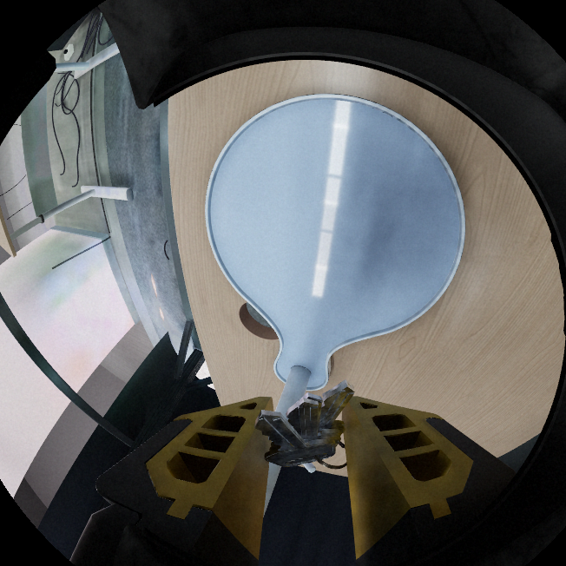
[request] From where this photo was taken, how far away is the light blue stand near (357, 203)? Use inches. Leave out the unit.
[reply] 5.0
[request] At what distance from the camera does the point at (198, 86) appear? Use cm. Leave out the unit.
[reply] 12.0
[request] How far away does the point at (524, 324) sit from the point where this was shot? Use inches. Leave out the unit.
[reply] 5.1
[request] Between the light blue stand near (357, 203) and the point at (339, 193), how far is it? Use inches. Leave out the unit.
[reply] 0.4
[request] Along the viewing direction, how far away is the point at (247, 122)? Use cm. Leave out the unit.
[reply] 11.5
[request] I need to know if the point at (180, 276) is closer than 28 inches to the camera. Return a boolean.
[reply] False
